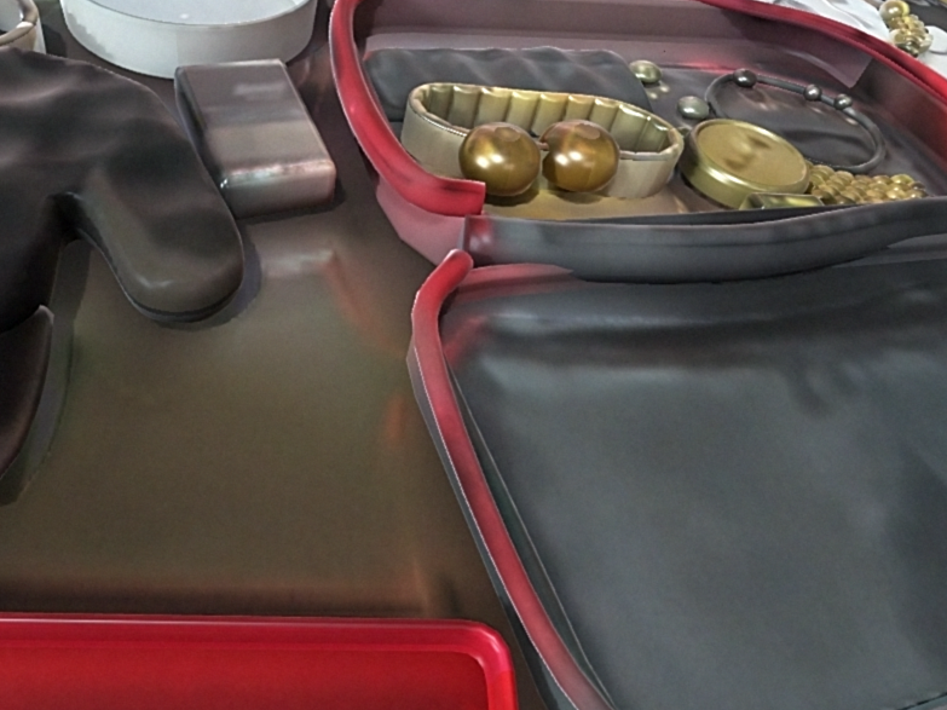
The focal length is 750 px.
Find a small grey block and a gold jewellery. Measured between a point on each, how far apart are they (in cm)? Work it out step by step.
Small grey block: at (269, 137), depth ~ 21.5 cm
Gold jewellery: at (480, 148), depth ~ 21.5 cm
Difference in the image plane ~ 6.1 cm
Depth difference = 21.5 - 21.5 = 0.0 cm
Distance = sqrt(difference in the image plane**2 + depth difference**2) = sqrt(6.1**2 + 0.0**2) = 6.1 cm
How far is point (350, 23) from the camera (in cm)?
24.8
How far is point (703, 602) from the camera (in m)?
0.14
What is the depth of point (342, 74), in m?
0.22
